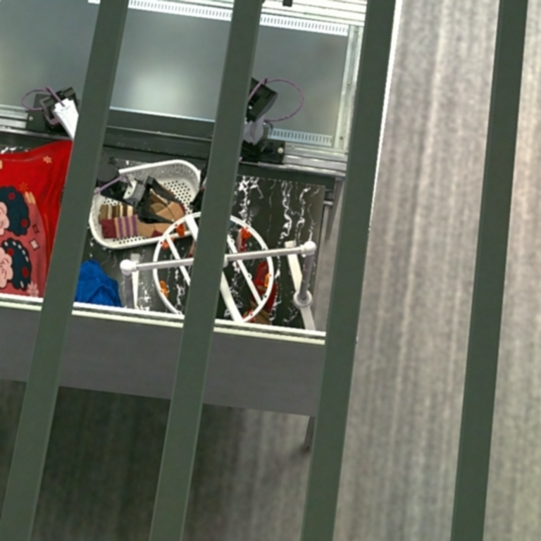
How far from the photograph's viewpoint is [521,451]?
450.0 centimetres

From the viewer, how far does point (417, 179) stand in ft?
15.66

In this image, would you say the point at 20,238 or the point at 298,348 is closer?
the point at 298,348

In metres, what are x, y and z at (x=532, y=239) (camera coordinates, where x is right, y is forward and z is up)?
(0.977, 4.718, 0.114)

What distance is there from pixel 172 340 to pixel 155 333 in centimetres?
6.5

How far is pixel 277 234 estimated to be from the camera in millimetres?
3901

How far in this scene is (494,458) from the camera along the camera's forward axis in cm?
449.1

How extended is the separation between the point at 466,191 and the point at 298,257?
44.41 inches

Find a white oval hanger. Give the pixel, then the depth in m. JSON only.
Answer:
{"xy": [268, 280], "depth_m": 3.474}

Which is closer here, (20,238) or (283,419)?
(20,238)

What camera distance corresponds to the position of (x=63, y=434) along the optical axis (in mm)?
4474

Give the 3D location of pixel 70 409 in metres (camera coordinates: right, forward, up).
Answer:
(-0.713, 4.498, -0.495)

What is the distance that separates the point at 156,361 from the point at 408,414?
1.49 meters

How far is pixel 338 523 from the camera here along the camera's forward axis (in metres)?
4.41

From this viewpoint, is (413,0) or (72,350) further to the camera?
(413,0)

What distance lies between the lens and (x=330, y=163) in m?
3.97

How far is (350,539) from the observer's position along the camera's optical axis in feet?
14.44

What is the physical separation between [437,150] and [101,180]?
181.2 centimetres
